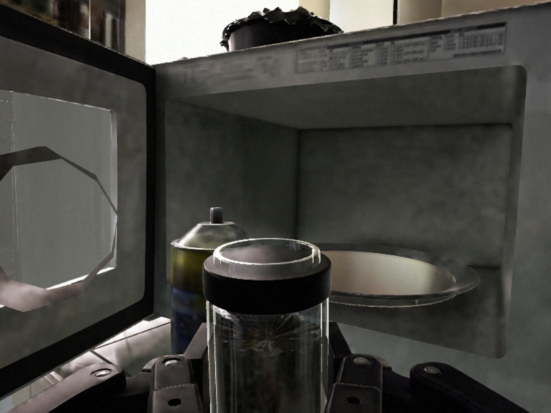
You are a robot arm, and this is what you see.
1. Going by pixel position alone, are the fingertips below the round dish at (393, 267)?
Yes.
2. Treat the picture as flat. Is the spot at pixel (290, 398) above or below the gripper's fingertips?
Below.
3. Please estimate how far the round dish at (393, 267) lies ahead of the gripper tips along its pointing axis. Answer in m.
About 0.358 meters.
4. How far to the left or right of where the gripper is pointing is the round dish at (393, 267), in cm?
Right by 16.0 centimeters.
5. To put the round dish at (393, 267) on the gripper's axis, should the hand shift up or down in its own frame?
Down.
